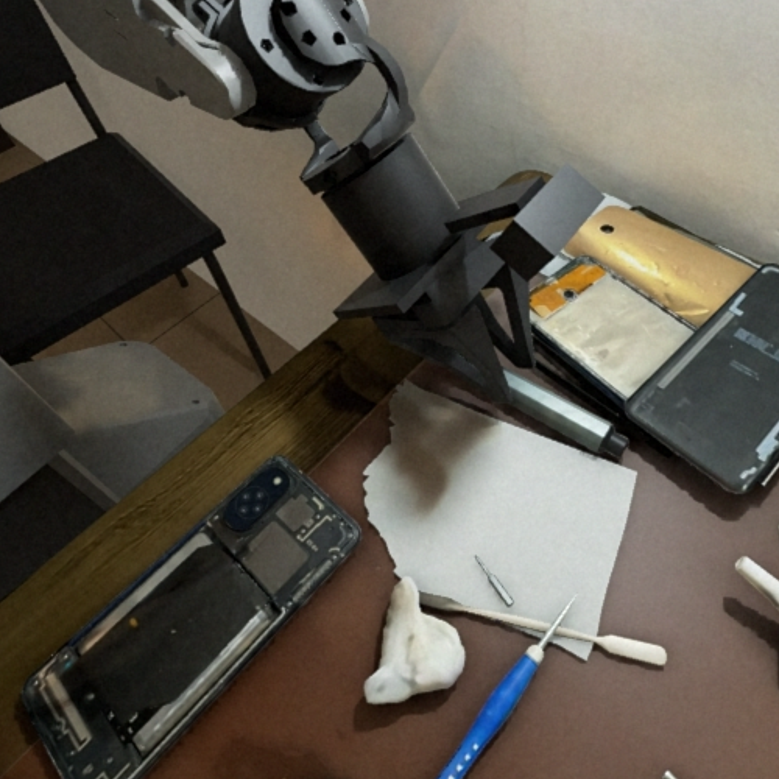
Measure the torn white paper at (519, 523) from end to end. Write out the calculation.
Actual span ≈ 13.9 cm
Edge pixels: (366, 467), (615, 559)
Span in the image = sqrt((615 - 366)^2 + (559 - 467)^2) = 265 px
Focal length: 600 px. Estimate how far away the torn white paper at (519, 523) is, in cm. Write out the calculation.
Distance from the camera = focal length * actual span / span in the image = 600 * 13.9 / 265 = 31.5 cm
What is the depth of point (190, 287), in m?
1.52
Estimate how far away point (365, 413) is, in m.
0.37
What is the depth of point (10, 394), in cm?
41.7
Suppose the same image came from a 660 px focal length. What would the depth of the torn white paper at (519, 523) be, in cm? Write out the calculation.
Distance from the camera = focal length * actual span / span in the image = 660 * 13.9 / 265 = 34.6 cm
